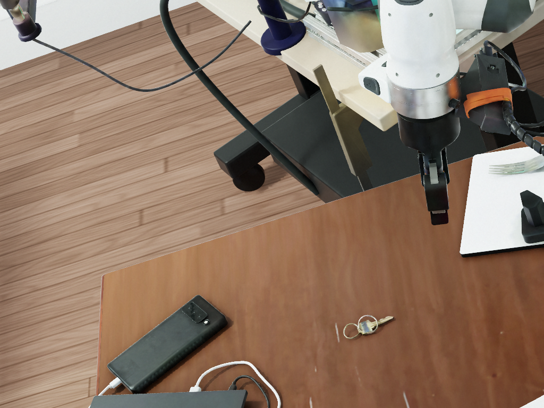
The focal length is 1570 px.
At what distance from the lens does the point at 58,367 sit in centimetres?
343.5

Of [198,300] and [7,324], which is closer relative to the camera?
[198,300]

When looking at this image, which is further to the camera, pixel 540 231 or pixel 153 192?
pixel 153 192

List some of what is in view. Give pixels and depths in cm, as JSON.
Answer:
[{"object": "white cable", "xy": [248, 363], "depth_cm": 209.0}, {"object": "silver fork", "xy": [525, 169], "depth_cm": 216.9}, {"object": "black phone", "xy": [201, 317], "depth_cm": 217.9}]

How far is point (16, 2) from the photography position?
2.174 metres

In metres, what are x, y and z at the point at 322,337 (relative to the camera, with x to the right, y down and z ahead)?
(0.067, 0.177, 2.085)

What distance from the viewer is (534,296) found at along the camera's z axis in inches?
78.76

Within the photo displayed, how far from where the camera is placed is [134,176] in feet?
12.664

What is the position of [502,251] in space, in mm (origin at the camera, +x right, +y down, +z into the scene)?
(305, 62, 2077)

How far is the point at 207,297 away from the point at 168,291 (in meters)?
0.071

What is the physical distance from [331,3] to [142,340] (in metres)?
0.603

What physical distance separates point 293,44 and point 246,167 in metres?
1.016

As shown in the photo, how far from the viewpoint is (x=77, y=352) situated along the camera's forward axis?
3.448m

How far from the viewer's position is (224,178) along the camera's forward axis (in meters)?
3.721

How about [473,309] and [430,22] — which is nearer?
[430,22]

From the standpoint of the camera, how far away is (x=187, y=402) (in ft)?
6.732

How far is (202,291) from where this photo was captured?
7.357 ft

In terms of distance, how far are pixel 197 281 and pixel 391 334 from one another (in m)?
0.348
